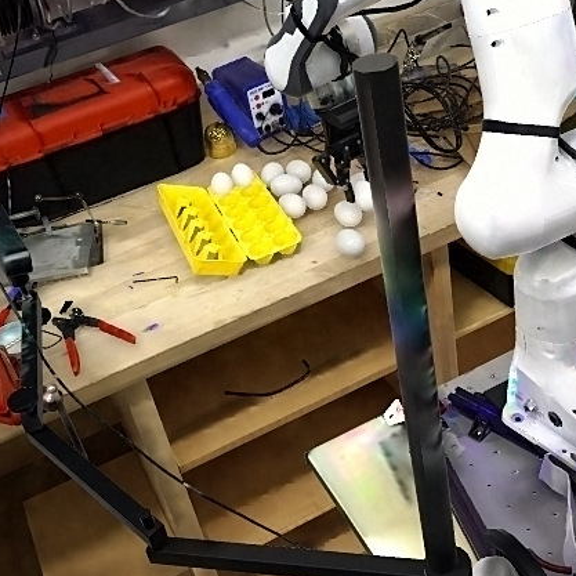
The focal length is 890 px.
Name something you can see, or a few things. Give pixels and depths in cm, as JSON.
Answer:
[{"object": "red handled pliers", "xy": [65, 328], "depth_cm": 153.0}, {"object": "yellow egg carton", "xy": [268, 225], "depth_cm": 164.1}]

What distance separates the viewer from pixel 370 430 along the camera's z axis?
1.27m

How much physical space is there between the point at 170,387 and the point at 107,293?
1.041 feet

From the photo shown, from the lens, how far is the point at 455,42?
2153mm

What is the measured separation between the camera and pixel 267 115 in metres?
1.92

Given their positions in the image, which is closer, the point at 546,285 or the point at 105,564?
the point at 546,285

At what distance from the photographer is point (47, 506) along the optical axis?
203.1cm

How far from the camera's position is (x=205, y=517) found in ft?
6.37

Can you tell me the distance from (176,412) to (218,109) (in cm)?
64.1

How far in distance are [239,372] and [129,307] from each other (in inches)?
14.18

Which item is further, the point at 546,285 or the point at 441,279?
the point at 441,279

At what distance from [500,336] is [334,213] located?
1032 millimetres

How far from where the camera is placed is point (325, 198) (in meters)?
1.67

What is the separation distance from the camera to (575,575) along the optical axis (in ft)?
3.16

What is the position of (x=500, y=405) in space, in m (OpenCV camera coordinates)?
(0.289, 0.159, 1.212)

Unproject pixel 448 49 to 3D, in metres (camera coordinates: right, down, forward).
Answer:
(0.394, -0.588, 2.154)

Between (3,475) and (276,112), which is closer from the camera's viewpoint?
(276,112)

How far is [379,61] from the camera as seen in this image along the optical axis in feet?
1.75
